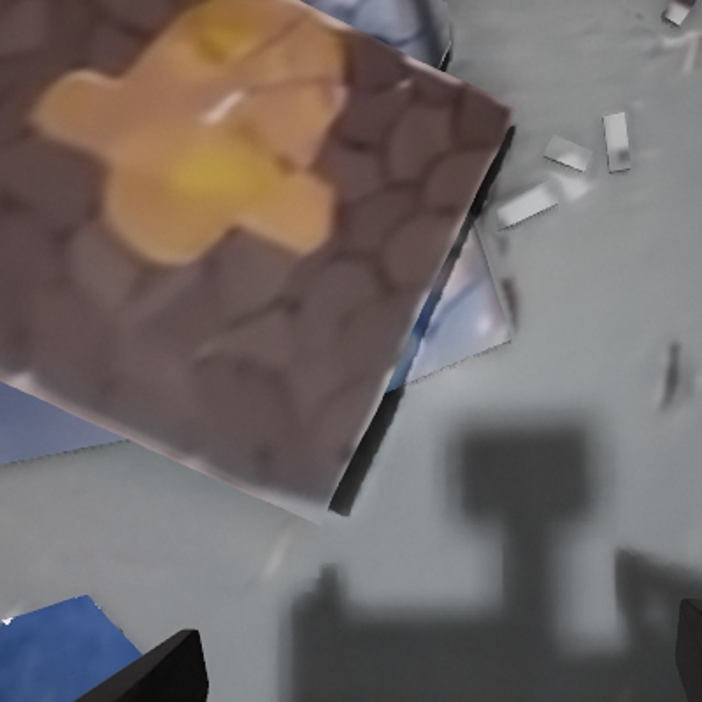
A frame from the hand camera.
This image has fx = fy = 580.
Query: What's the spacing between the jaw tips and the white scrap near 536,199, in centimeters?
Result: 13.5 cm
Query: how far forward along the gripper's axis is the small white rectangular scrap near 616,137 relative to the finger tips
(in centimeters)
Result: 11.5 cm
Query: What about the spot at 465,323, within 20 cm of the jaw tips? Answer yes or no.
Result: yes
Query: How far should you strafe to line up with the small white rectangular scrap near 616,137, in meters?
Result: 0.058 m to the right
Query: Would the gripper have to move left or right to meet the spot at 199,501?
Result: left
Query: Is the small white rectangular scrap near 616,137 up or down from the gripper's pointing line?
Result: up
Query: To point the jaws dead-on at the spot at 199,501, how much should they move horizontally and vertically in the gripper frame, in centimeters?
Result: 7.8 cm to the left, then 2.1 cm down
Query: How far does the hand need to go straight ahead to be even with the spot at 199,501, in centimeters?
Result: 8.2 cm
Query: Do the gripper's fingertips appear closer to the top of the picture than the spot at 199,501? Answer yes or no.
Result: no
